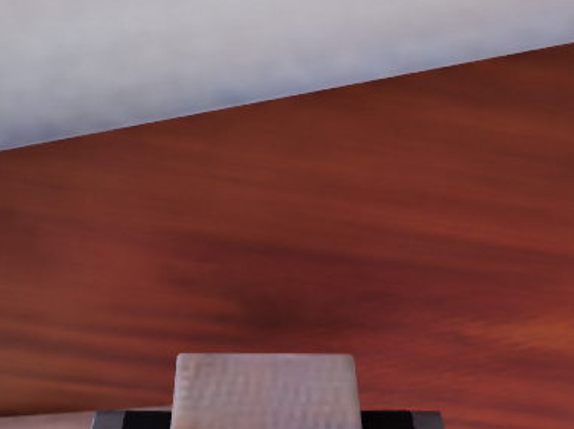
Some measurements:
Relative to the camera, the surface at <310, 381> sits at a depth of 11.0 centimetres.
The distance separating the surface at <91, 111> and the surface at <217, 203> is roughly 5.0 centimetres.
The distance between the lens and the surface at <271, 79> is 6.4 centimetres.
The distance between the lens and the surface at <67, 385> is 15.2 centimetres.
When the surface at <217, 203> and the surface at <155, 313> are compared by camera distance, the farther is the surface at <155, 313>.
